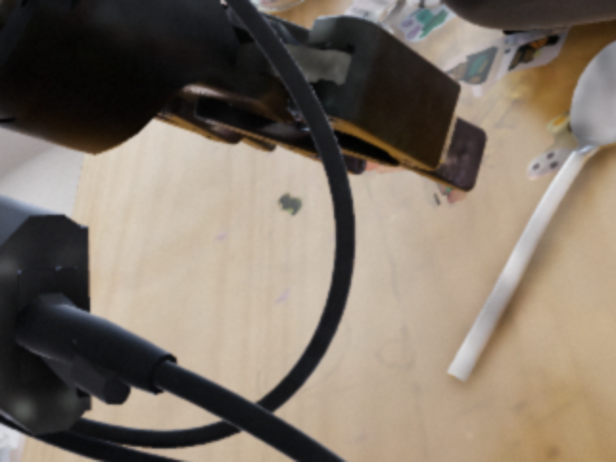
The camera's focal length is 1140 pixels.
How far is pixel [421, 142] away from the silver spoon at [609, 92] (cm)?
18.4 cm

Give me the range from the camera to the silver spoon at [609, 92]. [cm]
47.5 cm

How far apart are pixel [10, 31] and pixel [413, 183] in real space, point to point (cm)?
28.1 cm

